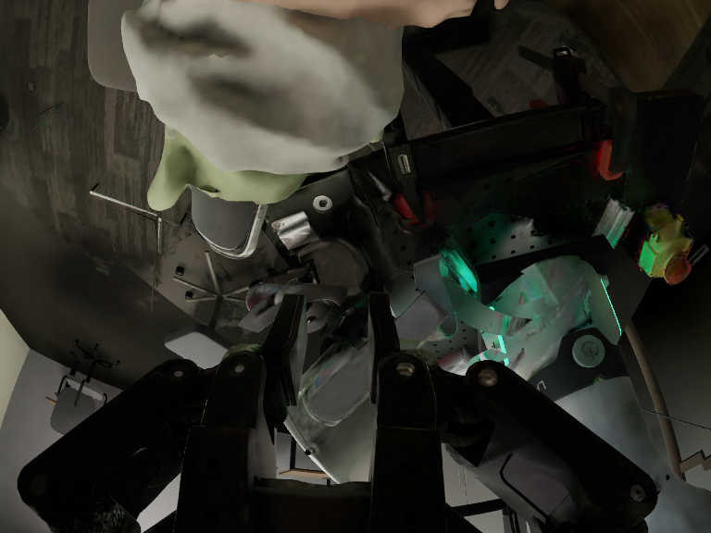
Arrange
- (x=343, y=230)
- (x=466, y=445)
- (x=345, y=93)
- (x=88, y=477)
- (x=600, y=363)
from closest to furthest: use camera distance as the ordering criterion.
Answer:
(x=88, y=477), (x=466, y=445), (x=345, y=93), (x=600, y=363), (x=343, y=230)

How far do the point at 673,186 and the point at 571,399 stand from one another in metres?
0.339

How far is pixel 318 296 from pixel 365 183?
0.118m

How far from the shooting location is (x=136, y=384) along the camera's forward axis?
0.064 metres

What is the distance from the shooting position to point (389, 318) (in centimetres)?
10.2

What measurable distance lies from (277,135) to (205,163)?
0.083 m

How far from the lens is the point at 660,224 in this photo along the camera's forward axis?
0.277m

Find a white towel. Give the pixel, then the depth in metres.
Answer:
(202, 68), 0.124 metres

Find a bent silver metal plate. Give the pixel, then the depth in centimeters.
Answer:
(300, 233), 34.3 centimeters

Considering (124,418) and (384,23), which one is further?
(384,23)

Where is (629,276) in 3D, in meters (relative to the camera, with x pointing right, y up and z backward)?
(0.472, -0.017, -0.412)

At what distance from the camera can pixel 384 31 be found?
6.34 inches

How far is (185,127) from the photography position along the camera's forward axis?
143 millimetres

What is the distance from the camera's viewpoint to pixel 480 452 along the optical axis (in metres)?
0.073

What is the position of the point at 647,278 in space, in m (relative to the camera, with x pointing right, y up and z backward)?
(0.536, -0.023, -0.419)

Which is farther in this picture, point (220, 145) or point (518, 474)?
point (220, 145)

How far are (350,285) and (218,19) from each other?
1.067ft

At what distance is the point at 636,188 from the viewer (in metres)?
0.288

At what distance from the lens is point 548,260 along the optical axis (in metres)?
0.297
